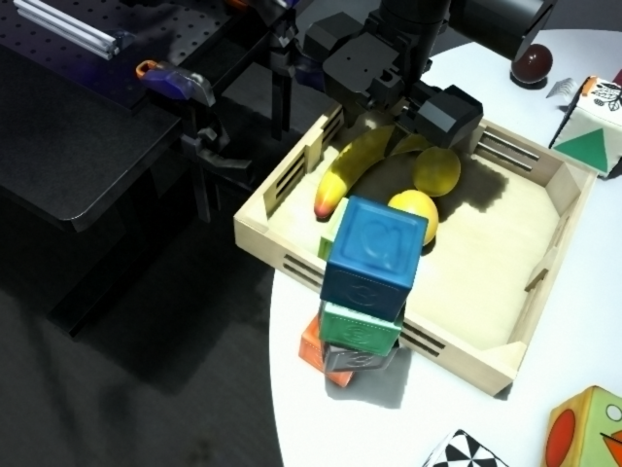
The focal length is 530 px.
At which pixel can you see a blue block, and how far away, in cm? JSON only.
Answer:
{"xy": [376, 281], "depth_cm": 31.2}

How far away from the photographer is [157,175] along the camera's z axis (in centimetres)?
148.4

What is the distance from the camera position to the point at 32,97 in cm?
62.2

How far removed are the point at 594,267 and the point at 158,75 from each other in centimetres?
52.6

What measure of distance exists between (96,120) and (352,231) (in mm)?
416

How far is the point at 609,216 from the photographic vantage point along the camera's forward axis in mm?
619

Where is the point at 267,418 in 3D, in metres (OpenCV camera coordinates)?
(-0.095, 0.406, 1.155)

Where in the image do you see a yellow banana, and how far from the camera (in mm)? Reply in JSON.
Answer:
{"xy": [374, 146], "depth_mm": 600}

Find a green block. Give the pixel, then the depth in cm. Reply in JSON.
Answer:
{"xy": [349, 335], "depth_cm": 37.8}

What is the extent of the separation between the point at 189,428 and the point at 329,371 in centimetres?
81.2

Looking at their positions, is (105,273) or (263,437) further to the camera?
(105,273)

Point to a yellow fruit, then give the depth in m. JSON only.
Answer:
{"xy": [436, 181], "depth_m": 0.572}

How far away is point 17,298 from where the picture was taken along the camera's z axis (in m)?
1.260

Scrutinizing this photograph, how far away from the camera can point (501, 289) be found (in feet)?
1.809

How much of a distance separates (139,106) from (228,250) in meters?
0.779

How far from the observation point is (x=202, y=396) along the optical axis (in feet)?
3.839

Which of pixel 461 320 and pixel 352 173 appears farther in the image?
pixel 352 173

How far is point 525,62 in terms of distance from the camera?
2.286 ft

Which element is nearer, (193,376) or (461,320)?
(461,320)

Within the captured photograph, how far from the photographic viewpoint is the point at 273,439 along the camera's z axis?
3.719 ft

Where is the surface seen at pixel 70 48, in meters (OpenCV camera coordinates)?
(-0.298, -0.230, 0.654)
